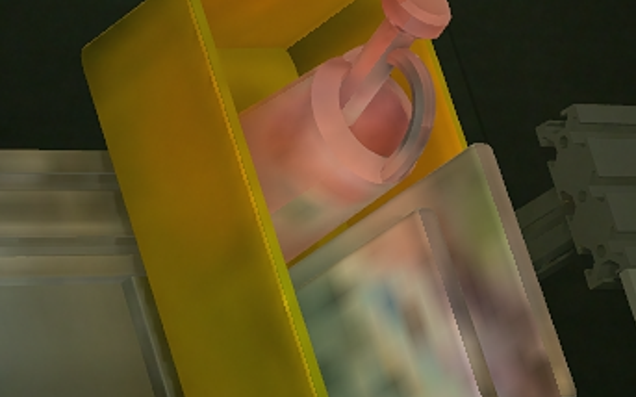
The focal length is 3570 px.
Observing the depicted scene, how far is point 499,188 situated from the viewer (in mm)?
1457

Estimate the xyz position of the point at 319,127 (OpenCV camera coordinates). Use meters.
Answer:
(0.001, -0.030, 1.491)

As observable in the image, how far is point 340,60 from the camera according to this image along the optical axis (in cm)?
151.4

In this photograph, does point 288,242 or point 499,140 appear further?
point 499,140

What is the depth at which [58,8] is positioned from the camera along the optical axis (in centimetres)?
270.5

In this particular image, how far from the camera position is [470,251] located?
1461mm

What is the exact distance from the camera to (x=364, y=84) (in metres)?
1.506

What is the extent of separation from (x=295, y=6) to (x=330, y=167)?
0.409 ft

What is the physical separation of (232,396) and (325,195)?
0.094 meters

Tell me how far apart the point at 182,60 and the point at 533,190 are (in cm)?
149.6

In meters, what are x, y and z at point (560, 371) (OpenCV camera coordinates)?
(0.097, 0.069, 1.430)

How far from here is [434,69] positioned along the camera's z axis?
1.580 meters

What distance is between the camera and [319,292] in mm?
1507

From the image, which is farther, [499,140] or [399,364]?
[499,140]

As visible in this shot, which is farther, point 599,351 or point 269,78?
point 599,351

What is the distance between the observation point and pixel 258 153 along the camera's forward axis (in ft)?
4.968

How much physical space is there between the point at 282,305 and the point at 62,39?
125.3cm
